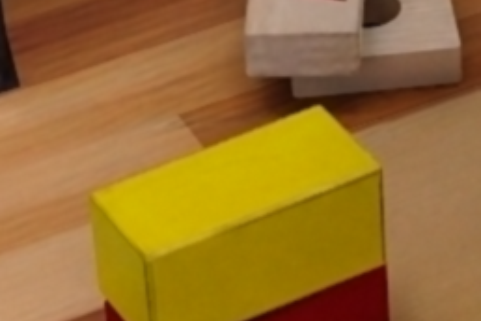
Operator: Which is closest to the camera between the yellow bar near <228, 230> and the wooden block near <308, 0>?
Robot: The yellow bar.
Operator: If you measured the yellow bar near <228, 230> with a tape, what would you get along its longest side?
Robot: 0.069 m.
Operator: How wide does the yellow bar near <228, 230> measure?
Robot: 0.039 m.
